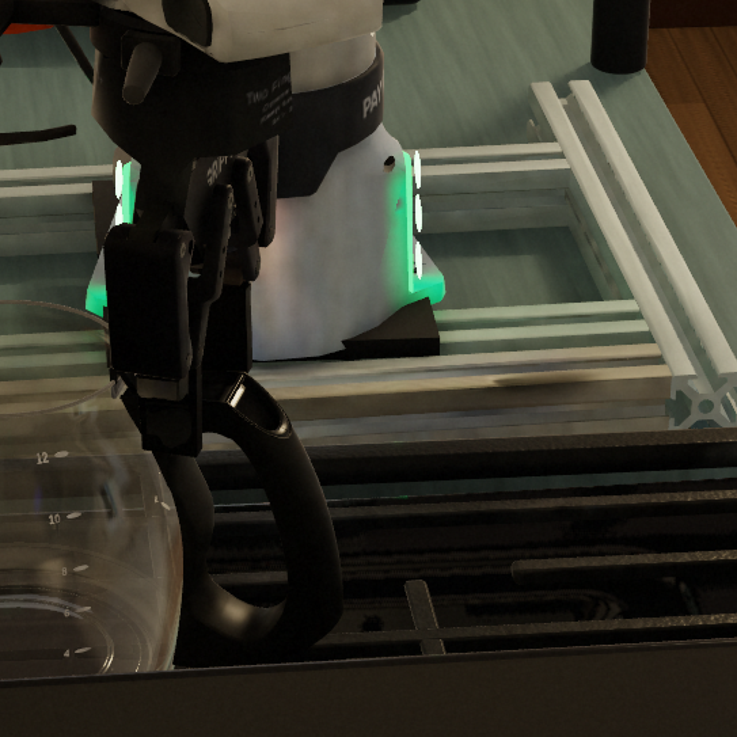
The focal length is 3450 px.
closer to viewer point (449, 614) vs point (513, 71) - Point (449, 614).
point (553, 296) observed depth - 1.91 meters.
distance from point (202, 646) to point (553, 296) - 0.59 meters.
closest to lens, point (101, 33) or point (481, 361) - Point (101, 33).
